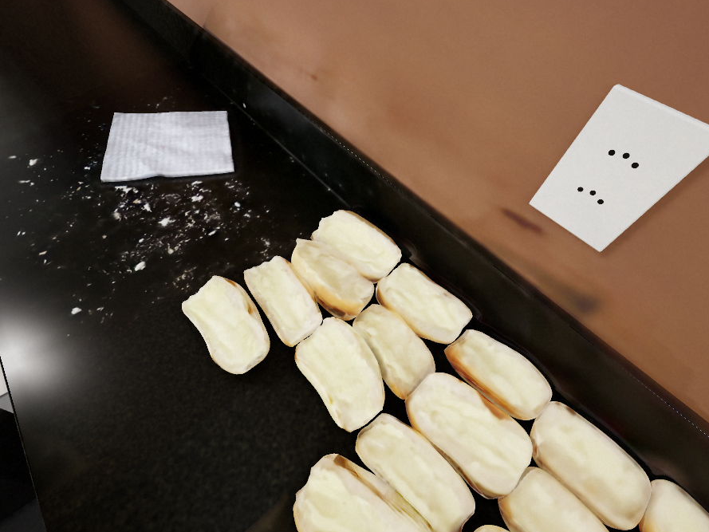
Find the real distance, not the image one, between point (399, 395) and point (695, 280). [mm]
280mm.
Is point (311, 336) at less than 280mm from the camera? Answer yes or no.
No.
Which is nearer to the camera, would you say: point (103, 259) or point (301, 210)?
Point (103, 259).
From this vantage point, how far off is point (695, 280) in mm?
282mm.
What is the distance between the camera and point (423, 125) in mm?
407mm.
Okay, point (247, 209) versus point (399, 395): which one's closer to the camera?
Point (399, 395).
